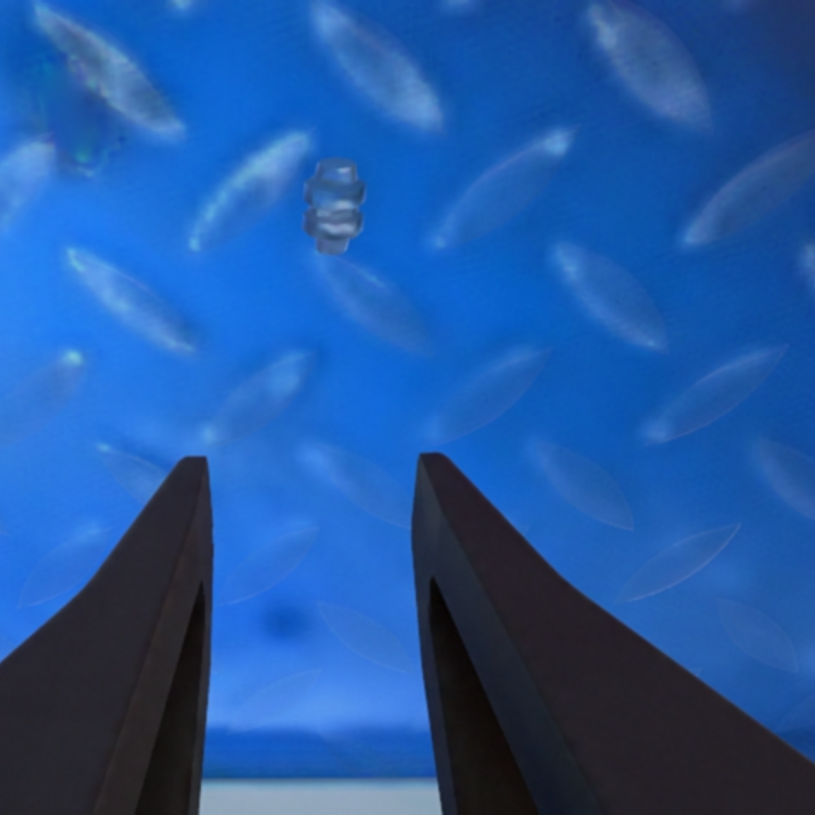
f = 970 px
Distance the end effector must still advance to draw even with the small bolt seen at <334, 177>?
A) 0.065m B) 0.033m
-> A) 0.065m
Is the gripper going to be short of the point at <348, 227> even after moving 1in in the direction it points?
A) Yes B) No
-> A) Yes
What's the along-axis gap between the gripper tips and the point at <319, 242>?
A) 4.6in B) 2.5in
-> B) 2.5in
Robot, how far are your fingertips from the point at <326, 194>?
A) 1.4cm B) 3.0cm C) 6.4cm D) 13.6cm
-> C) 6.4cm
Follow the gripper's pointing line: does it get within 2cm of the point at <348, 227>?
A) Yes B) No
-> A) Yes
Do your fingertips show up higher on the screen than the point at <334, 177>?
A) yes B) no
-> B) no
